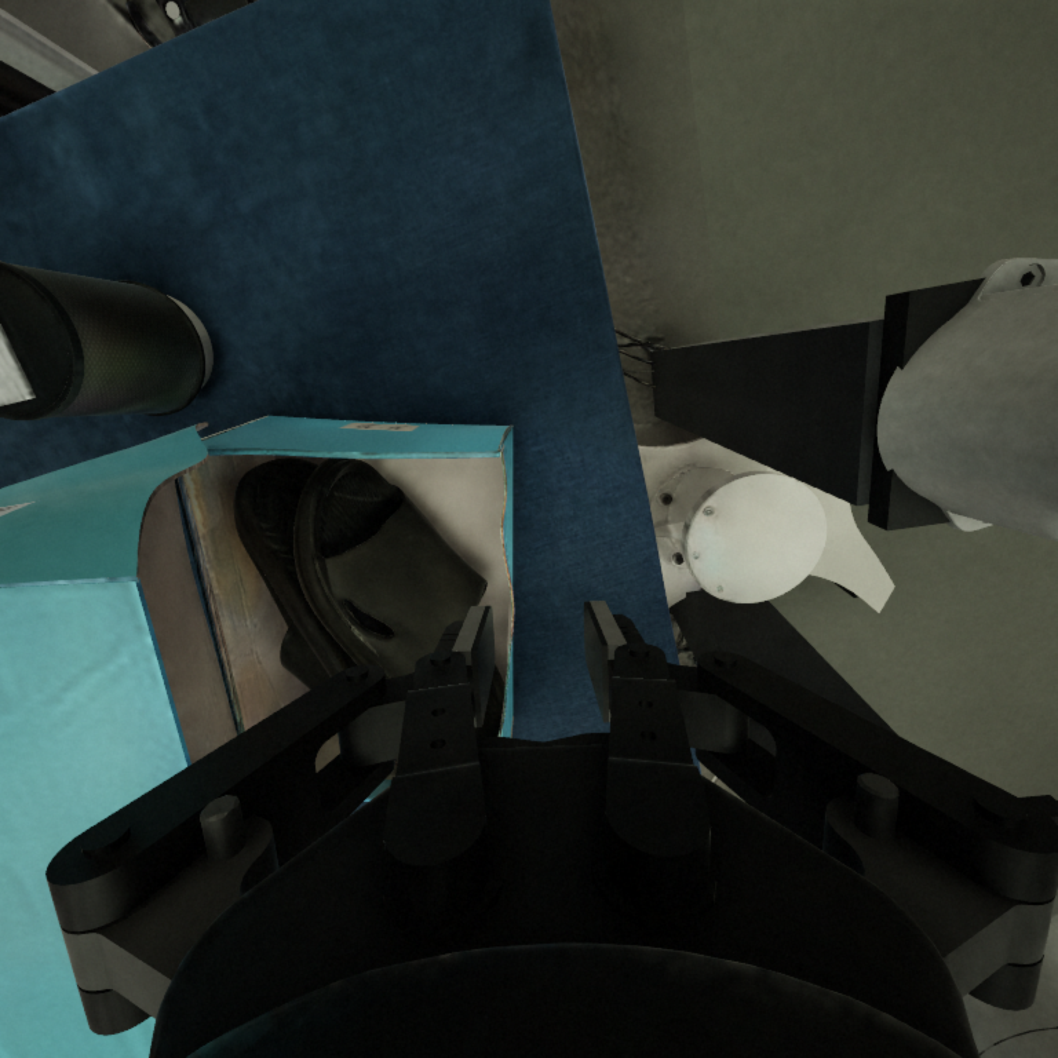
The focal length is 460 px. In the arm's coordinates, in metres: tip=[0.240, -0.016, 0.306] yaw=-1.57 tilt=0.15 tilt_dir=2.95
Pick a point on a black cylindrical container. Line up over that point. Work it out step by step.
Black cylindrical container: pixel (97, 365)
Where the gripper would land: (541, 476)
Gap right in the image ≈ -0.243 m
Gap up in the image ≈ 0.094 m
Image right, in the arm's axes = (cos(yaw), sin(yaw)) = (cos(-1.57), sin(-1.57)) = (0.001, -1.000)
Image up, in the arm's axes = (-sin(yaw), cos(yaw)) = (1.000, 0.001)
Move = gap right × image right + gap up × image up = -0.243 × (0.001, -1.000) + 0.094 × (1.000, 0.001) = (0.094, 0.243) m
New position = tip + move = (0.240, -0.016) + (0.094, 0.243) = (0.334, 0.227) m
Length of the move = √(0.094² + 0.243²) = 0.261 m
Already lined up (within 0.02 m)? 0.261 ≥ 0.02, so no
